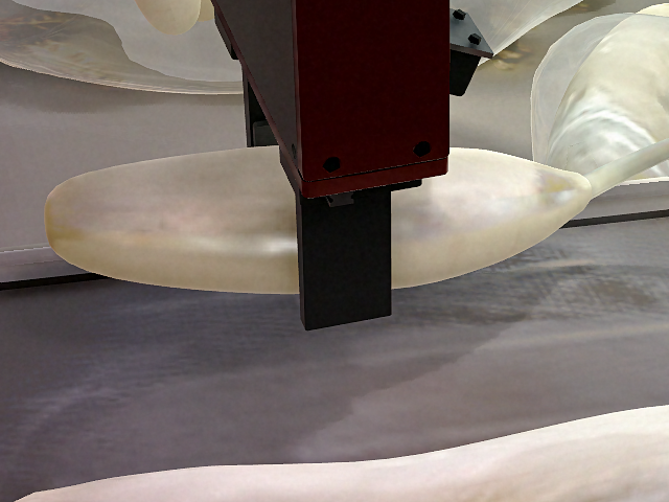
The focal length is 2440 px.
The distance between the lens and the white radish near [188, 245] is 763 mm.
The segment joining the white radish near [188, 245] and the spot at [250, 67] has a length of 61 mm.
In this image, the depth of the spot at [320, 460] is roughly 765 mm.
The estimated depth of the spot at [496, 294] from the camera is 846 mm.
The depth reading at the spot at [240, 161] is 774 mm.
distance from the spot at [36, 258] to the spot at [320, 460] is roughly 145 mm
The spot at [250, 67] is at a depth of 742 mm.
